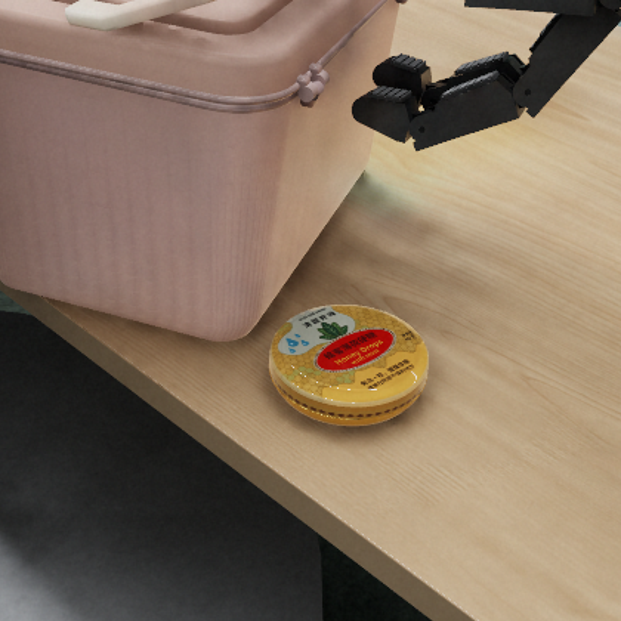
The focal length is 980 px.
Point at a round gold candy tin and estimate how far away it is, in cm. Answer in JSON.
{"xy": [367, 367], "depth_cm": 43.0}
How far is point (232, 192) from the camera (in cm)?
40.8
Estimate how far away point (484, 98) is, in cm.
44.4
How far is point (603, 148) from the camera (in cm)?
67.4
